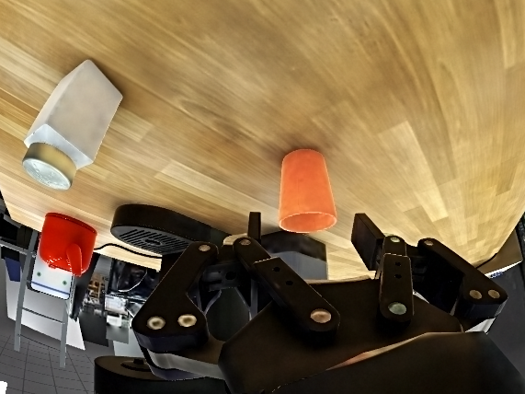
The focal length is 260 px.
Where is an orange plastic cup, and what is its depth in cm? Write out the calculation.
Position in the image: (316, 214)
Edge pixels: (308, 149), (308, 232)
Apparent span = 232 - 149 = 83 px
True span ~ 6.3 cm
Depth = focal length * true span / apparent span = 260 * 6.3 / 83 = 19.7 cm
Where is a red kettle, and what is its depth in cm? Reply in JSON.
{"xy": [69, 246], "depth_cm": 30.9}
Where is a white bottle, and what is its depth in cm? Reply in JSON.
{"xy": [86, 111], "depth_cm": 10.9}
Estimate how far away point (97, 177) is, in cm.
22.3
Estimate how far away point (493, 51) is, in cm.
10.2
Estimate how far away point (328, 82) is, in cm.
13.6
